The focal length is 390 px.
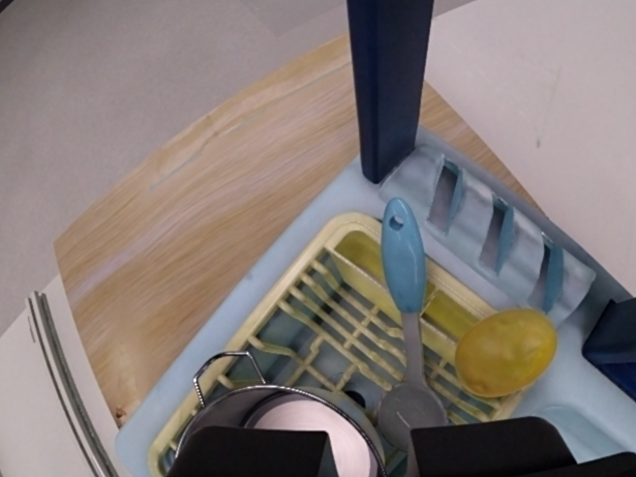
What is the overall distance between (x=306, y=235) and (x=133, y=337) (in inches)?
7.84

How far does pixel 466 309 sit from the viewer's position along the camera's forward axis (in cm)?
17.0

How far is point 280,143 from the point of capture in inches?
12.91

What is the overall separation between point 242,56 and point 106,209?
125.7 cm

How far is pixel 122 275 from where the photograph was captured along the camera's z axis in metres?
0.32

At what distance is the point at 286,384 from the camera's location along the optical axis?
23.0 cm

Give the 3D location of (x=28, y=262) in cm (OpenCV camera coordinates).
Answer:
(-122.3, 8.0, 130.7)

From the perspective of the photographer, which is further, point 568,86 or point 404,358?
point 568,86

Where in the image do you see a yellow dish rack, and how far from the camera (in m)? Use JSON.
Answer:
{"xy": [352, 260], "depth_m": 0.220}

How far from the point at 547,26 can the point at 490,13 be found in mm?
71

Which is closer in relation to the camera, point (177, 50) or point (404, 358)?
point (404, 358)

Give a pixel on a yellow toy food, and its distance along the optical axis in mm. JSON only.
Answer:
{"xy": [519, 349], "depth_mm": 137}

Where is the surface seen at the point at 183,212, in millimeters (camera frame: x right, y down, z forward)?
(-118, -23, 325)

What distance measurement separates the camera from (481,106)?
32.7cm

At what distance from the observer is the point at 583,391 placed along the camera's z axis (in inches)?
5.92

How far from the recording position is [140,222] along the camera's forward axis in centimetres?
33.1

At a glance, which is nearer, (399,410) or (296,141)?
(399,410)

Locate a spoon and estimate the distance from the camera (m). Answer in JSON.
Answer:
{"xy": [402, 291], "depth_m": 0.163}

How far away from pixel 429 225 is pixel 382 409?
0.343 ft

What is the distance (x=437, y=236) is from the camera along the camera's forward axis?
0.19 metres
